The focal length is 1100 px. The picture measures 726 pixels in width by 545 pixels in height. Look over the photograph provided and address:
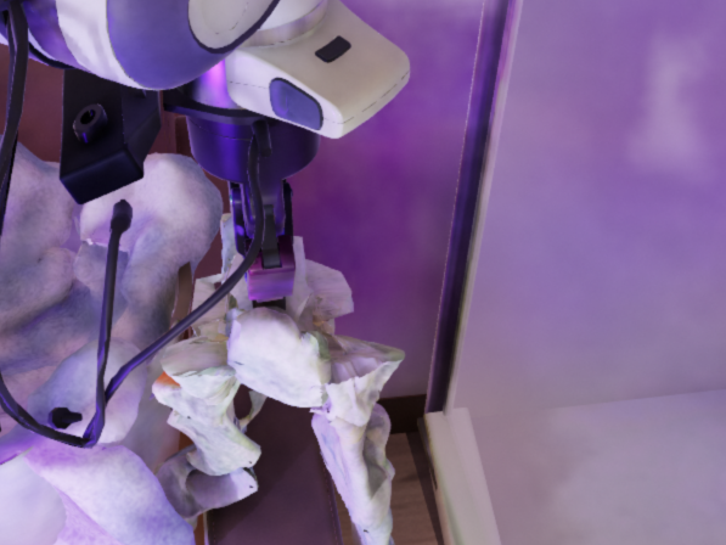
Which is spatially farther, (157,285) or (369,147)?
(369,147)

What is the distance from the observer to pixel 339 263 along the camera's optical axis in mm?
1550

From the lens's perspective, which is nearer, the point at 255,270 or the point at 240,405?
the point at 255,270

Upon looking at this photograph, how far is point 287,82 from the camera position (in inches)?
21.23

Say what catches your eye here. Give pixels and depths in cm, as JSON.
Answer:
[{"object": "light cloth", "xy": [287, 348], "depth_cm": 65.8}]

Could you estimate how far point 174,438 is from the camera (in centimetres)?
93.9

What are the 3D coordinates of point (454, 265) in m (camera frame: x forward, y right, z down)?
(1.581, 0.131, -0.010)

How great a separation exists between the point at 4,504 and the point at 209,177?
498 mm

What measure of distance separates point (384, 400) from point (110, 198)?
0.904 metres

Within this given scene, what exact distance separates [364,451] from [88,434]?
238 millimetres

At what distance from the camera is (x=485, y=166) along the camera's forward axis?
1.456m

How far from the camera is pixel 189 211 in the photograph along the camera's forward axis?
930mm

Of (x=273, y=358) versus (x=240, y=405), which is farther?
(x=240, y=405)

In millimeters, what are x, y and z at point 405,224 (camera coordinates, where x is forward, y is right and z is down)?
(1524, 59, -66)

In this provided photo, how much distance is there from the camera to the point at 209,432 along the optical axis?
2.567ft

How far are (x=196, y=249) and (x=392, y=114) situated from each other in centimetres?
53.0

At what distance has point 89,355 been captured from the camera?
0.794 meters

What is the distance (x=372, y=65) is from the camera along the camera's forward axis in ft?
1.819
